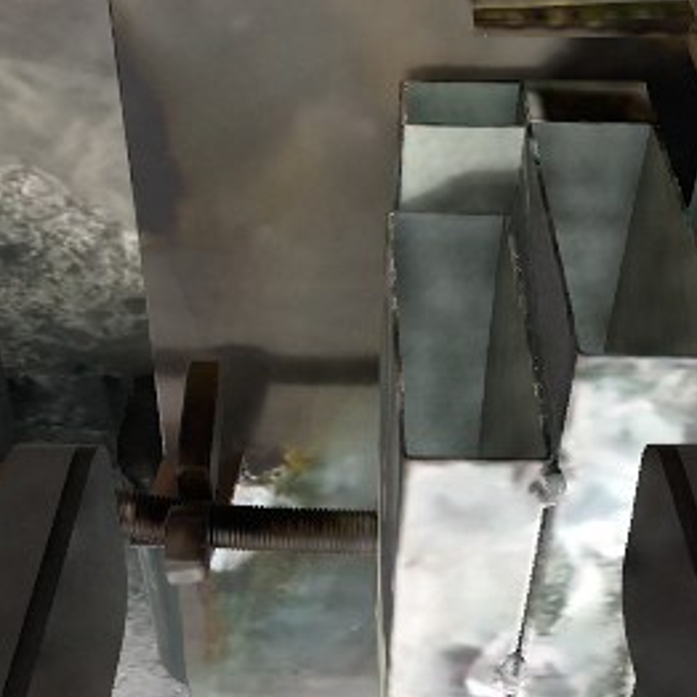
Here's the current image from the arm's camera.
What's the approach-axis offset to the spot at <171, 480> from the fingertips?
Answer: 26.9 centimeters
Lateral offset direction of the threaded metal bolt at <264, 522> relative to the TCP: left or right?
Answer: left
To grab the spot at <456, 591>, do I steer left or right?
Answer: right
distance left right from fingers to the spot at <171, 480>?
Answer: 7.3 centimeters to the left
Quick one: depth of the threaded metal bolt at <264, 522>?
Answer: 41.1 centimeters
